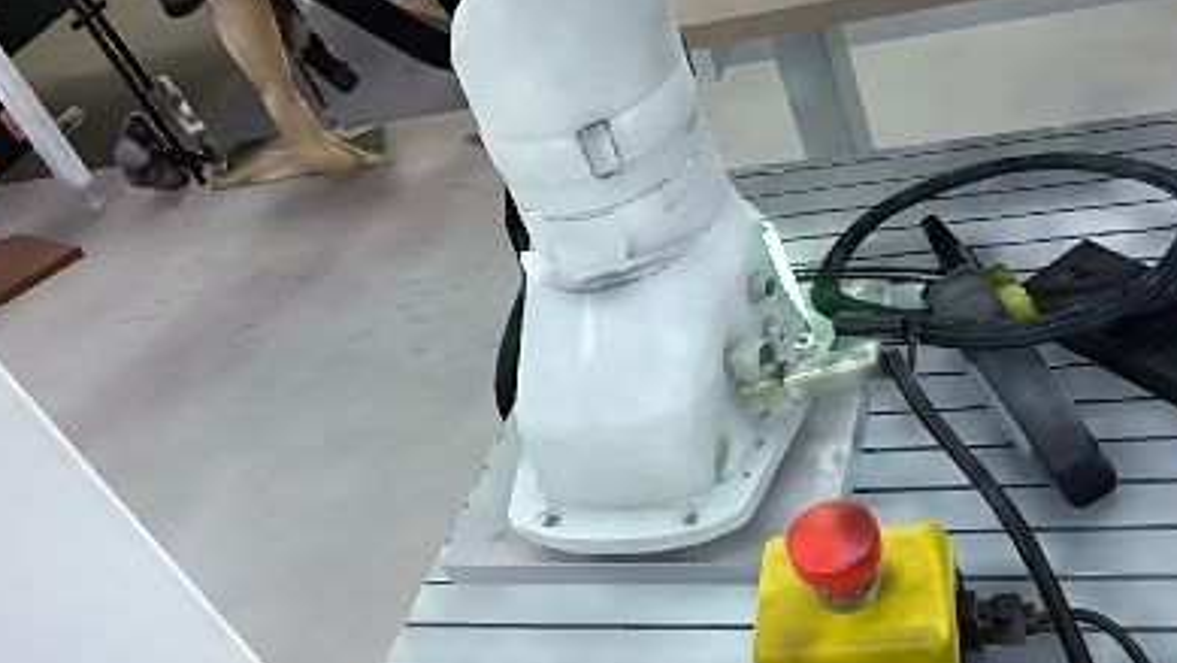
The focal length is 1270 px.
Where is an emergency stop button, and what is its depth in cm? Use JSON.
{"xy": [891, 643], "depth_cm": 52.0}
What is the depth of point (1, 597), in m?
0.26
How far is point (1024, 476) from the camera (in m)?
0.65
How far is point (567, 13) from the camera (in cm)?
54.6
